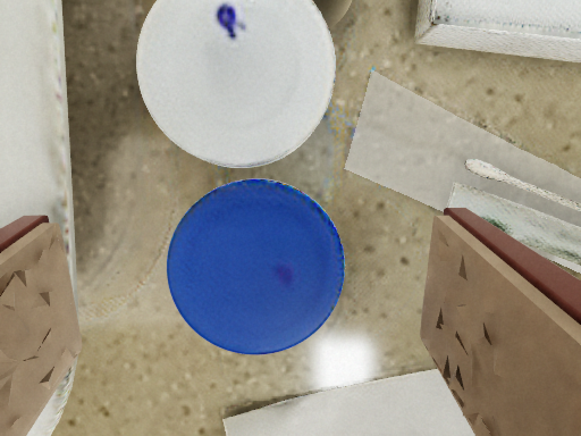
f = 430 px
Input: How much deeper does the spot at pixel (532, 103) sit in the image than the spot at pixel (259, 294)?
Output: 5.4 centimeters
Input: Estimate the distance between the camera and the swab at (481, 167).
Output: 14.6 centimeters
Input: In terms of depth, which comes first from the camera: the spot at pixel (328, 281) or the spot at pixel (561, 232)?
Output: The spot at pixel (328, 281)
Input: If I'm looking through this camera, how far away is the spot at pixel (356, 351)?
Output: 15.4 centimeters
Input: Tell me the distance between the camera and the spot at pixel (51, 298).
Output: 6.0 centimeters
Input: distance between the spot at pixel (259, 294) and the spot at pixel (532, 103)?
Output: 12.0 centimeters
